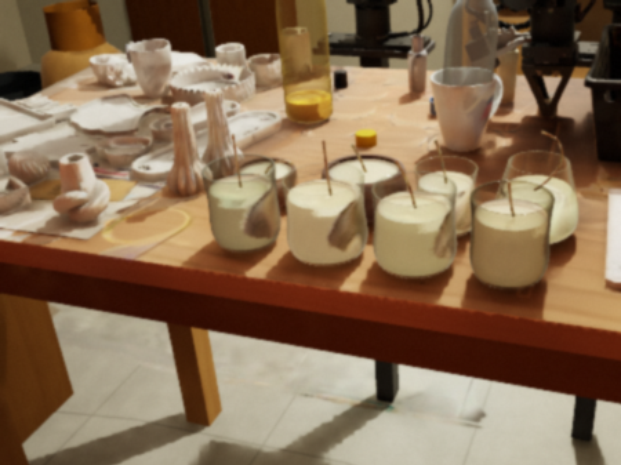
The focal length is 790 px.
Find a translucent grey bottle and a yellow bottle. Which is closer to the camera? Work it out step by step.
Translucent grey bottle: at (465, 40), depth ≈ 92.4 cm
Yellow bottle: at (302, 75), depth ≈ 107.6 cm
Compare the depths: 92.4 < 107.6
Closer: translucent grey bottle
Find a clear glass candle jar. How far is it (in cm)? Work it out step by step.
Position in the image: (522, 244)
Edge pixels: (470, 234), (548, 234)
Apparent size = 548 - 470 = 78 px
Actual size ≈ 6.8 cm
Depth = focal length × actual size / apparent size = 790 × 6.8 / 78 = 68.9 cm
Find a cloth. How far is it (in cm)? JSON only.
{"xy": [48, 224], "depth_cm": 87.6}
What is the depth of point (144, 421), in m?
1.82
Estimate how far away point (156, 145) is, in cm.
106.9
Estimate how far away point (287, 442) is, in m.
1.74
